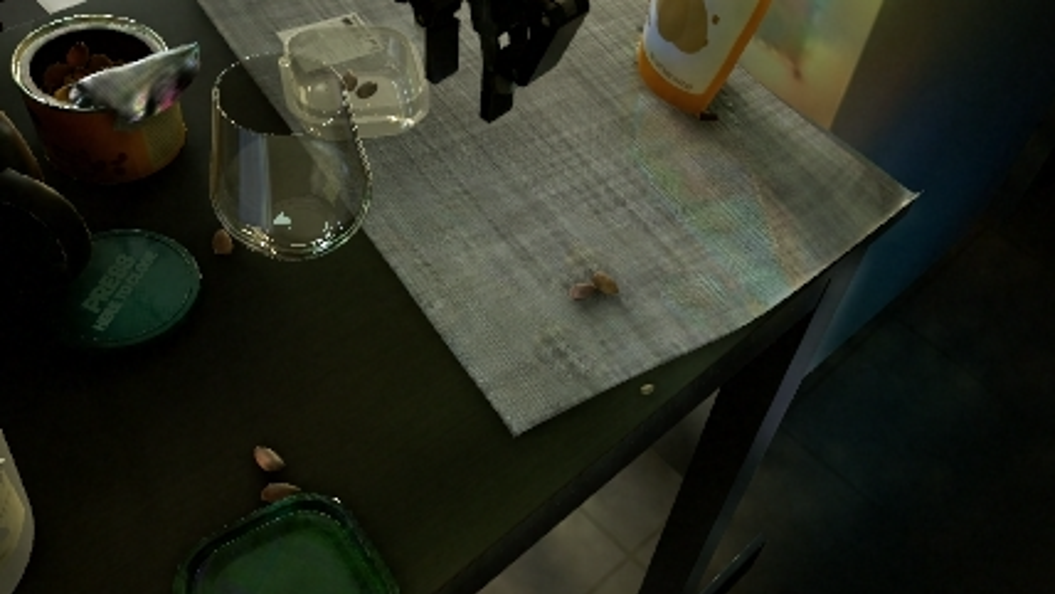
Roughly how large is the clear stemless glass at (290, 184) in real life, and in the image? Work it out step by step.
Real size ≈ 11.6 cm
Opposite edges: (290, 52), (290, 260)
Apparent size = 260 - 52 = 208 px
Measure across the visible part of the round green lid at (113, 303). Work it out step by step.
Real size ≈ 8.7 cm
Opposite edges: (70, 347), (176, 241)
Apparent size = sqrt((176 - 70)^2 + (347 - 241)^2) = 150 px
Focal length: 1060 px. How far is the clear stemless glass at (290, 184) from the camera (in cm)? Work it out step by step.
Depth = focal length * real size / apparent size = 1060 * 11.6 / 208 = 59.1 cm
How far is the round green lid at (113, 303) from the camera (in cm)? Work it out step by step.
Depth = focal length * real size / apparent size = 1060 * 8.7 / 150 = 61.5 cm
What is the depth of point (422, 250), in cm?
66.0
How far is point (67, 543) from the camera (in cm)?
51.6
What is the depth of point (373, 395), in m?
0.594
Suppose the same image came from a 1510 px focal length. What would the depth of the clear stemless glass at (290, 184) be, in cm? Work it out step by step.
Depth = focal length * real size / apparent size = 1510 * 11.6 / 208 = 84.2 cm
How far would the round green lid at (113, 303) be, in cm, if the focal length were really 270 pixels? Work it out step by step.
Depth = focal length * real size / apparent size = 270 * 8.7 / 150 = 15.7 cm
